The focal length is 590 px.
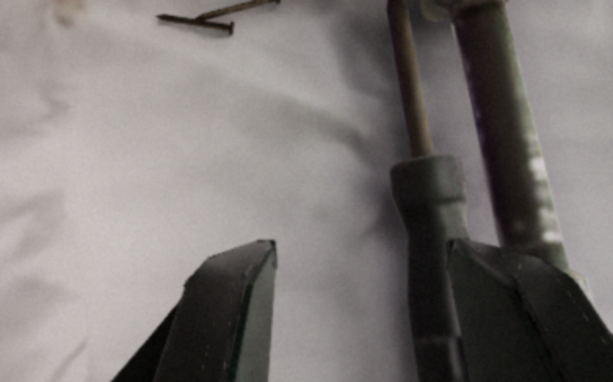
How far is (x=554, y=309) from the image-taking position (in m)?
0.07

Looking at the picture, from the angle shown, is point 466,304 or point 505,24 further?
point 505,24

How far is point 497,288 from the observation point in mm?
75

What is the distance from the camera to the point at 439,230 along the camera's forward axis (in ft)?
0.48

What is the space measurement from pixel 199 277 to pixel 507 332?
0.04 meters

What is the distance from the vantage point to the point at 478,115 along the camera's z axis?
0.15 meters

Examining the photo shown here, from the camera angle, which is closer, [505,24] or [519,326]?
[519,326]

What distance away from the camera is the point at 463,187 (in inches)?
5.88

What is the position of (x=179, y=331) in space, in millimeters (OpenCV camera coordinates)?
(-14, 15, 65)

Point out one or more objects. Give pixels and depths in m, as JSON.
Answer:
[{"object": "small nail", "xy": [240, 7], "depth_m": 0.169}]

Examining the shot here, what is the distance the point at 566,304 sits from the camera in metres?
0.07

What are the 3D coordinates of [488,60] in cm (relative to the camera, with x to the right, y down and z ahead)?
(4.7, -3.4, 15.3)

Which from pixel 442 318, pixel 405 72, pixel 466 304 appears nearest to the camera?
pixel 466 304

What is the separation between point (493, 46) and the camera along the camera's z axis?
0.502ft

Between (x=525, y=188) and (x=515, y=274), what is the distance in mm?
78

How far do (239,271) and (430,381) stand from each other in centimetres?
8.1

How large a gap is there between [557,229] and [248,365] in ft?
0.34

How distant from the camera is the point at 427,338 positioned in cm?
14.1
